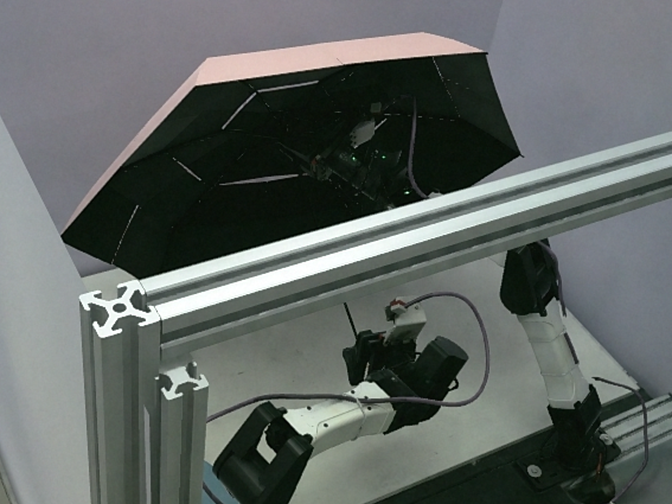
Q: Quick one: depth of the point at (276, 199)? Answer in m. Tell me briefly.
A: Maybe 2.0 metres.
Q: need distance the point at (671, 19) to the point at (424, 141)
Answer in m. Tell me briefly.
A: That's roughly 0.5 metres.
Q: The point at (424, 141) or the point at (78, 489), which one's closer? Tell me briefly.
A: The point at (78, 489), by the look of it.
